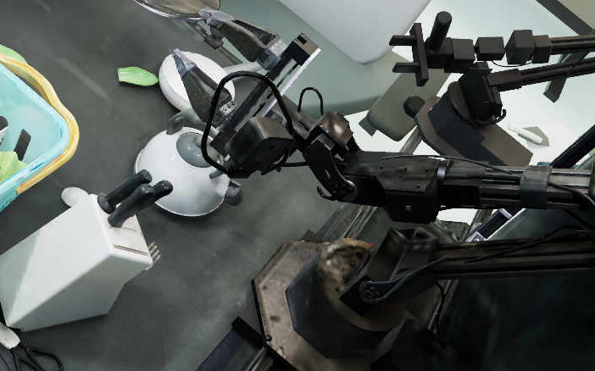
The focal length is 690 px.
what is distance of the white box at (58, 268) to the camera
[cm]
67.5 centimeters
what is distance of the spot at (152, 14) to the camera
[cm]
110.3 centimeters
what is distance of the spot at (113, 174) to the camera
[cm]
88.1 centimeters
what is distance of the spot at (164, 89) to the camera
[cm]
98.0 centimeters
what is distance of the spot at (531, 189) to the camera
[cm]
62.0 centimeters
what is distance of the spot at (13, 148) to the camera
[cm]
77.0 centimeters
